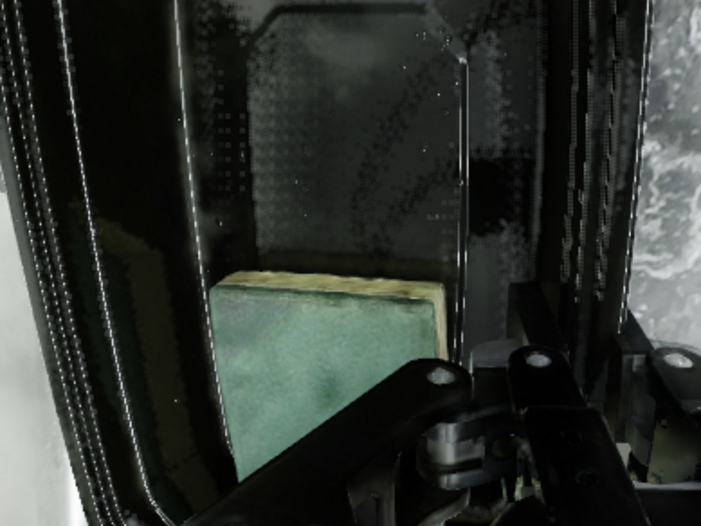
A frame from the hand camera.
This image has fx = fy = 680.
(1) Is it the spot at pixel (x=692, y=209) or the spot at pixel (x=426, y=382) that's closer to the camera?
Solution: the spot at pixel (x=426, y=382)
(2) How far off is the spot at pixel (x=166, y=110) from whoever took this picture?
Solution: 20.8 centimeters
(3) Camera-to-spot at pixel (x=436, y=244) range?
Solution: 19.6 centimeters
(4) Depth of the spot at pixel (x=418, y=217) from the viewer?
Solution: 19.5 centimeters
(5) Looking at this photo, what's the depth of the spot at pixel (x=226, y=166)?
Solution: 21.4 centimeters
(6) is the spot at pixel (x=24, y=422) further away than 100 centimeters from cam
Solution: no
